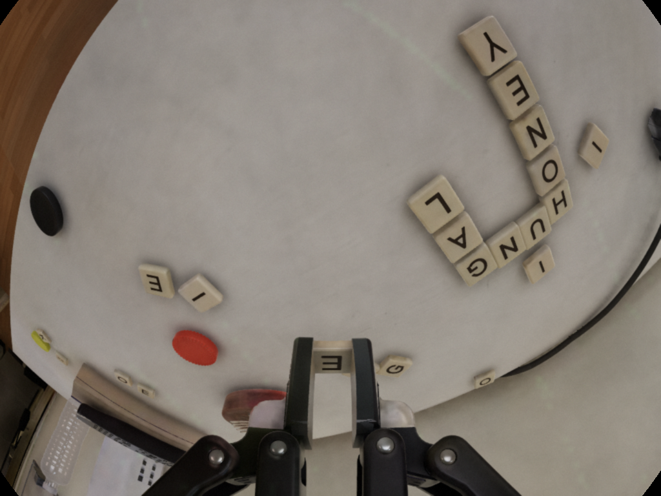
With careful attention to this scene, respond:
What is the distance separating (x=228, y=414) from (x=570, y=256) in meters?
0.276

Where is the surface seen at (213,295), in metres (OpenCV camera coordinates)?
(-0.060, 0.024, 0.131)

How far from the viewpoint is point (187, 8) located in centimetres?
6.5

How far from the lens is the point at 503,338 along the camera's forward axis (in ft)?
0.542

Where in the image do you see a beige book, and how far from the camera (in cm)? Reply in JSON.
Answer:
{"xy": [146, 416], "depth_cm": 22.3}

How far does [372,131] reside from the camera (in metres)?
0.095

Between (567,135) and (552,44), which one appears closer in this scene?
(552,44)

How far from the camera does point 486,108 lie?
8.8 cm

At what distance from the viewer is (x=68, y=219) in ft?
0.361

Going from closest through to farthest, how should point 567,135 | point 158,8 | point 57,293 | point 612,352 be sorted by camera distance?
point 158,8 < point 567,135 < point 57,293 < point 612,352

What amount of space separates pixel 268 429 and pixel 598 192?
0.199m

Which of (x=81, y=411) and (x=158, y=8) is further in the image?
(x=81, y=411)

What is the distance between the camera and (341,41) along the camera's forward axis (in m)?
0.077

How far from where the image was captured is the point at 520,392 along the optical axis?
216mm

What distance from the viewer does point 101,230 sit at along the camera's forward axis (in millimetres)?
115

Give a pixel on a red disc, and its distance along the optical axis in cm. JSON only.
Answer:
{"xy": [200, 346], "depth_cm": 15.4}

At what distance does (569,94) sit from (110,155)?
0.710 ft

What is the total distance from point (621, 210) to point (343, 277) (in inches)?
7.66

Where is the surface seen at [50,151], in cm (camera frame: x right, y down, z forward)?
(-15.5, -5.3, 8.7)
